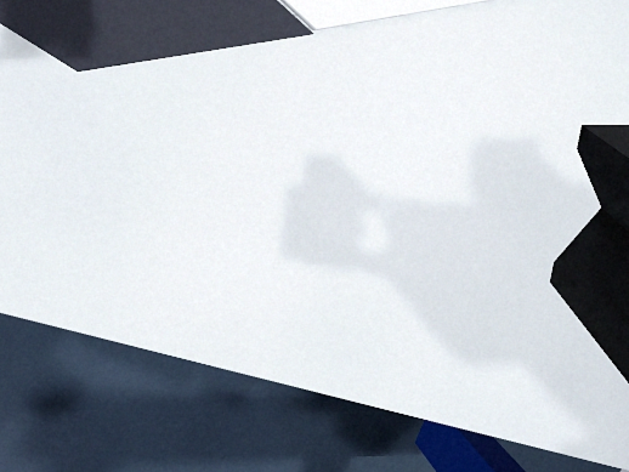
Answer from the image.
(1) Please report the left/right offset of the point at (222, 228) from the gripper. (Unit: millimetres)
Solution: Something like 10 millimetres to the left.
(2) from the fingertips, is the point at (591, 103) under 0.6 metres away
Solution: Yes.
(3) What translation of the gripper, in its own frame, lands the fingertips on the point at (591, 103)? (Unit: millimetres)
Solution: You'd move 162 millimetres to the right, 57 millimetres down and 234 millimetres forward.
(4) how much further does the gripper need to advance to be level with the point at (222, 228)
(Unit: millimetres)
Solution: About 195 millimetres along the axis.
